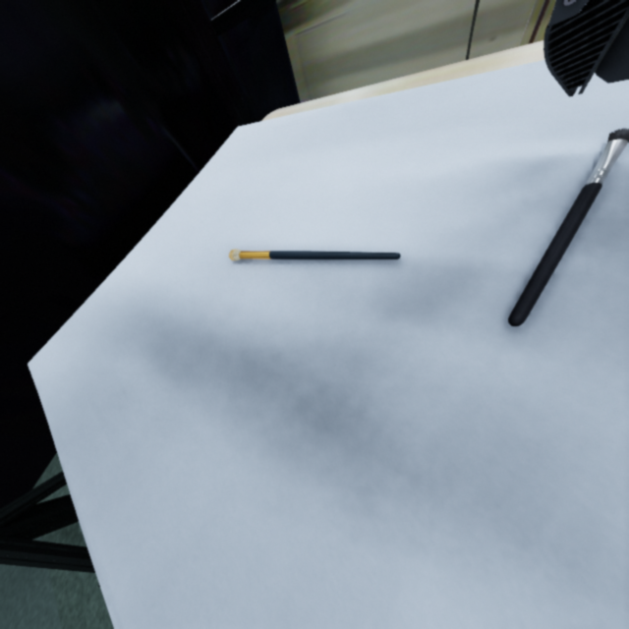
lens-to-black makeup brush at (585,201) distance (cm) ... 10.4
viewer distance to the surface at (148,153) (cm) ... 93.8
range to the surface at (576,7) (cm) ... 7.7
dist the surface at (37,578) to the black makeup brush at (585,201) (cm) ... 189.0
